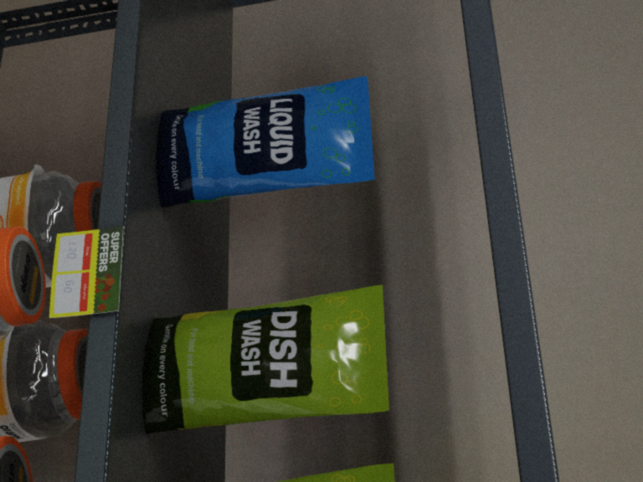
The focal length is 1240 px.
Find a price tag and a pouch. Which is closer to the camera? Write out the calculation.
Price tag: at (95, 277), depth ≈ 121.0 cm
Pouch: at (333, 151), depth ≈ 136.2 cm
Depths: 121.0 < 136.2
Closer: price tag
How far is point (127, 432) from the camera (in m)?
1.162
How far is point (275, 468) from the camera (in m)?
1.894
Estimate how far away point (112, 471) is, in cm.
110.7
